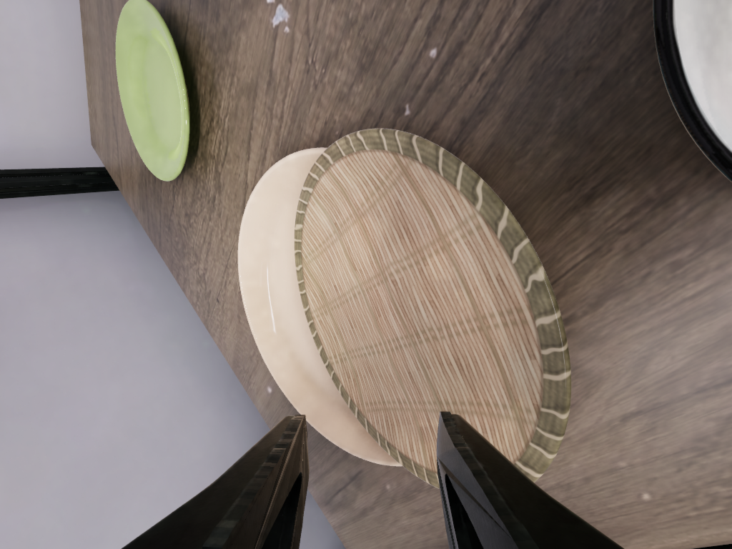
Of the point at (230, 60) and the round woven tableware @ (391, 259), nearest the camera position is the round woven tableware @ (391, 259).
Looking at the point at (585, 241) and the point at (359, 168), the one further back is the point at (359, 168).
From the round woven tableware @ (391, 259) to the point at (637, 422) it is twelve centimetres.
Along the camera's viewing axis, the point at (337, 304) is twenty-two centimetres out.
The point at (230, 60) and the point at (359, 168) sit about eighteen centimetres from each other.
